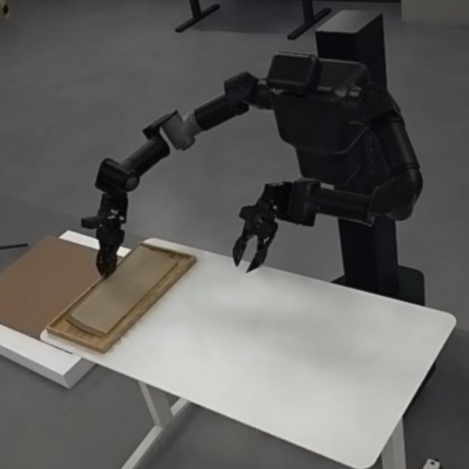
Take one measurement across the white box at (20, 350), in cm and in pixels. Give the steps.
Actual size ≈ 13.4 cm
Endpoints: (16, 361), (27, 336)
Apparent size = sqrt((27 - 16)^2 + (361 - 336)^2) = 27 px
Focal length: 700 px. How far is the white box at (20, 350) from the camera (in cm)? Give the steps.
Depth = focal length * actual size / apparent size = 700 * 13.4 / 27 = 347.4 cm
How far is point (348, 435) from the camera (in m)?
1.75
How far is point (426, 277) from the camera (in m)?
3.35
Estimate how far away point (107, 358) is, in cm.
215.5
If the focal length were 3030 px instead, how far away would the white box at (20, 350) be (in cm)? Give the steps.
Depth = focal length * actual size / apparent size = 3030 * 13.4 / 27 = 1503.8 cm
